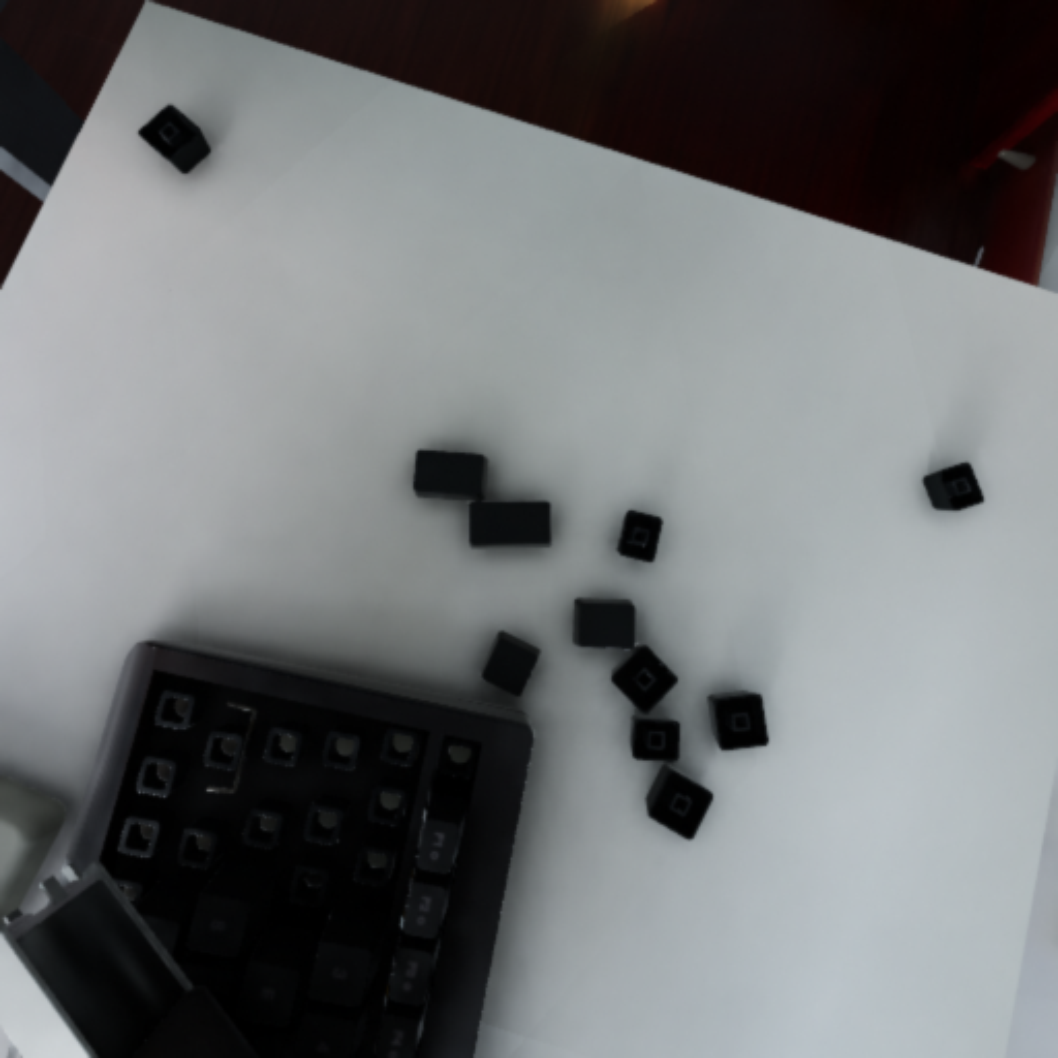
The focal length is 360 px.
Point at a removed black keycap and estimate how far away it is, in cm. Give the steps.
Location: (509, 532)
Edge pixels: (469, 526), (551, 523)
Span in pixels = √((551 - 469)² + (526 - 523)²) = 82 px
Real span ≈ 3.0 cm
Depth = focal length × real span / span in pixels = 360 × 3.0 / 82 = 13.2 cm
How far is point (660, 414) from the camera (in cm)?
14.5
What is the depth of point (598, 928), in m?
0.128
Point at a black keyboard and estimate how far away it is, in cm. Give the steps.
Location: (286, 850)
Edge pixels: (76, 820), (501, 905)
Span in pixels = √((501 - 76)² + (905 - 820)²) = 433 px
Real span ≈ 14.1 cm
Depth = focal length × real span / span in pixels = 360 × 14.1 / 433 = 11.7 cm
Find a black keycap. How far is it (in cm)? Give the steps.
Location: (682, 811)
Edge pixels: (665, 826), (690, 776)
Span in pixels = √((690 - 665)² + (826 - 776)²) = 56 px
Real span ≈ 1.9 cm
Depth = focal length × real span / span in pixels = 360 × 1.9 / 56 = 12.2 cm
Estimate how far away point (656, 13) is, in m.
1.001
